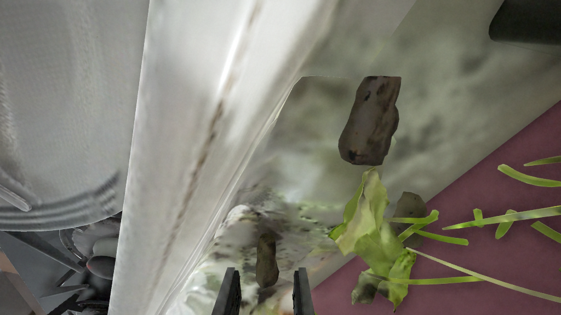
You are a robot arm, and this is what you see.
In the gripper's frame of reference, is the small steel spoon at x=12, y=200 up or down from the jaws' axis, and how much? Roughly is fine. Write numbers in words.
Answer:
up four centimetres
depth of the pan support at x=35, y=239
Roughly is fine. Write numbers in words.
Answer:
seventeen centimetres
What is the projected distance from the fingertips to point x=516, y=68 along the approach direction? Roughly is fine. Write numbers in words.
Answer:
three centimetres
Which one are the fingertips closer to: point x=75, y=194 or point x=497, y=128?
Answer:
point x=75, y=194
How far is the pan support at x=35, y=239 laterally from where the fingertips are? Roughly is fine. Write numbers in words.
Answer:
left twenty-two centimetres
What's the left-right separation from the fingertips to point x=516, y=68? Roughly is fine. Write numbers in words.
Answer:
right twelve centimetres
How should I move, left or right, to get my gripper in line with the small steel spoon at x=12, y=200?
Answer:
left
